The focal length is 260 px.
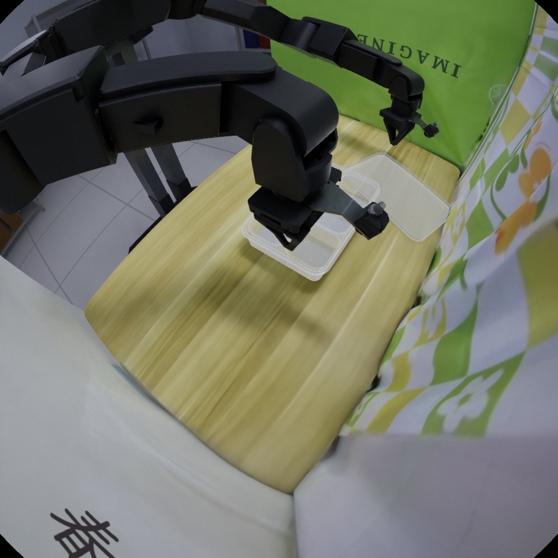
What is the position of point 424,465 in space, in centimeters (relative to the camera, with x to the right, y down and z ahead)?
(9.2, 11.8, 11.7)

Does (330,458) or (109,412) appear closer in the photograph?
(109,412)

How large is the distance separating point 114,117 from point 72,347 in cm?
39.1

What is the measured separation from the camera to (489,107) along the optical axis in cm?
44.1

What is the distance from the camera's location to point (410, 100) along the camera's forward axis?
43.6cm

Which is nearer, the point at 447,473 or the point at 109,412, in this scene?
the point at 447,473

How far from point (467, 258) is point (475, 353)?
0.117 metres

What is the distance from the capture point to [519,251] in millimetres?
122

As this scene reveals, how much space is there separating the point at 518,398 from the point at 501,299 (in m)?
0.095

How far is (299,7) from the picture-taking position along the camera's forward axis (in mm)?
488

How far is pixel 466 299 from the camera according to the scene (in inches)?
8.17

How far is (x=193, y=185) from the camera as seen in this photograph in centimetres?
171.2

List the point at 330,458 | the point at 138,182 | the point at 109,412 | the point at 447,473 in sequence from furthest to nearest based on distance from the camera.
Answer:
the point at 138,182 > the point at 330,458 > the point at 109,412 > the point at 447,473

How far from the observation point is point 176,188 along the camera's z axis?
0.885 meters

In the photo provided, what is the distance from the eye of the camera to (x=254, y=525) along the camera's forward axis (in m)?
0.205

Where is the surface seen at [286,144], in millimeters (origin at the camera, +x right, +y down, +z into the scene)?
(6, -105, 184)

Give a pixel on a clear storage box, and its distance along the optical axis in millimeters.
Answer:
(293, 264), 449 millimeters

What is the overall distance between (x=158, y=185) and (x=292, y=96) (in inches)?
30.24
